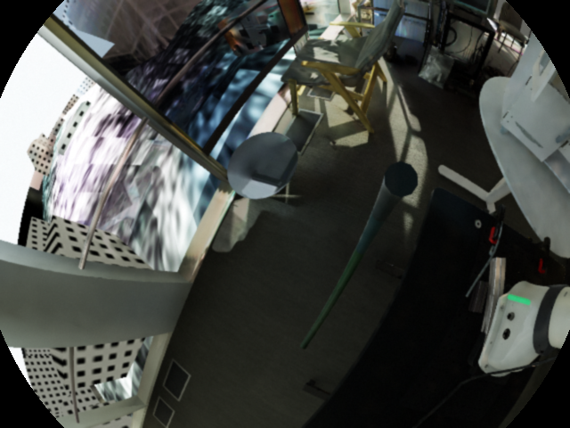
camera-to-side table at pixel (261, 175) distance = 1.18 meters
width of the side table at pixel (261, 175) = 0.44 meters
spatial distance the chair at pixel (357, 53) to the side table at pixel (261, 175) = 1.26 meters
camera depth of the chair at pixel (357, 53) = 1.26 meters
